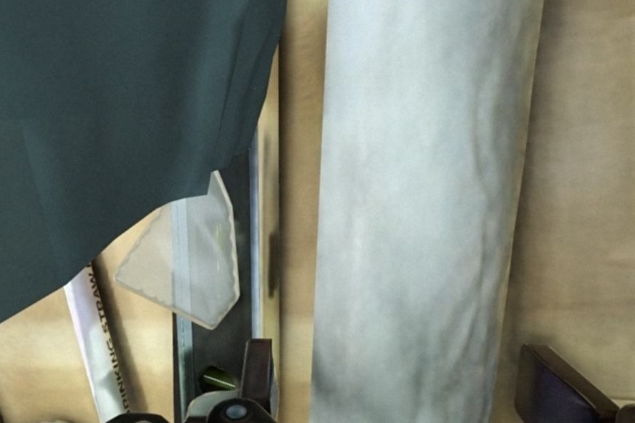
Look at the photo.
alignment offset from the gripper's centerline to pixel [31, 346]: Left: 17.1 centimeters / down: 5.7 centimeters
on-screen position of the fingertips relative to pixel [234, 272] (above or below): Below
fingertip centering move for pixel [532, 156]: Right: 4.1 centimeters / up: 6.0 centimeters
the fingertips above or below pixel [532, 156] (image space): Below
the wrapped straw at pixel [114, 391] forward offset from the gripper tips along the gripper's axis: 7.3 centimeters
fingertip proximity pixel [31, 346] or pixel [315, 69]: Pixel [315, 69]
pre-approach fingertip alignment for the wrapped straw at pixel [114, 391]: Left: 10.9 centimeters / down: 5.4 centimeters
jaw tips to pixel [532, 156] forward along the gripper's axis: 0.8 centimeters
